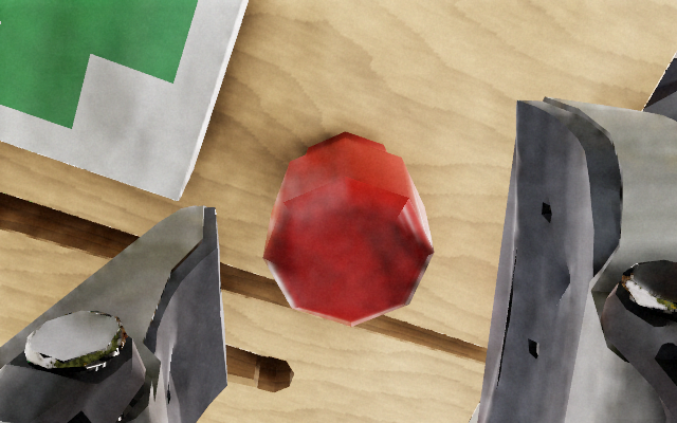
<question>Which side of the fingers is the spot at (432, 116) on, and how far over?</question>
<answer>Right 14 millimeters.</answer>
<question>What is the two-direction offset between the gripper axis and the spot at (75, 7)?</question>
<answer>Left 39 millimeters / up 34 millimeters.</answer>
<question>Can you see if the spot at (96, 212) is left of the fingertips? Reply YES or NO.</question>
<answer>YES.</answer>
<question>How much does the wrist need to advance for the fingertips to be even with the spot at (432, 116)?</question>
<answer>22 millimeters.</answer>
